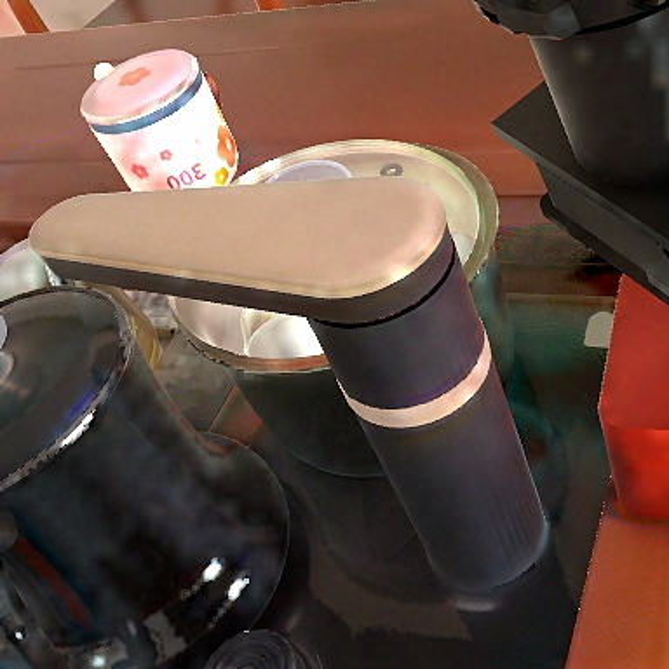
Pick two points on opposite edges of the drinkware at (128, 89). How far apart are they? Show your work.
Actual size ≈ 8.0 cm
Opposite edges: (82, 100), (196, 74)
Size in the image = √((196 − 82)² + (100 − 74)²) = 117 px
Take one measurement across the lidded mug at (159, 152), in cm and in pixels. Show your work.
Actual size ≈ 7.7 cm
Opposite edges: (119, 172), (224, 121)
Size in the image = √((224 − 119)² + (172 − 121)²) = 117 px
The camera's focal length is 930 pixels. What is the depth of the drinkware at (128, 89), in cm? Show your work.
Distance from the camera = focal length × actual size / size in the image = 930 × 8.0 / 117 = 63.6 cm
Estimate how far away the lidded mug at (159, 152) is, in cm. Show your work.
Distance from the camera = focal length × actual size / size in the image = 930 × 7.7 / 117 = 61.2 cm
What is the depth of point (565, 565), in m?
0.41
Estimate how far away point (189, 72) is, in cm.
59.1
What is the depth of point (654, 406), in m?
0.35
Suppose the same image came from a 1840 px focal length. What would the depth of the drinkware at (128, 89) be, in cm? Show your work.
Distance from the camera = focal length × actual size / size in the image = 1840 × 8.0 / 117 = 125.8 cm
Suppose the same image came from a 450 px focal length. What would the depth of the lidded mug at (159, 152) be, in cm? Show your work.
Distance from the camera = focal length × actual size / size in the image = 450 × 7.7 / 117 = 29.6 cm
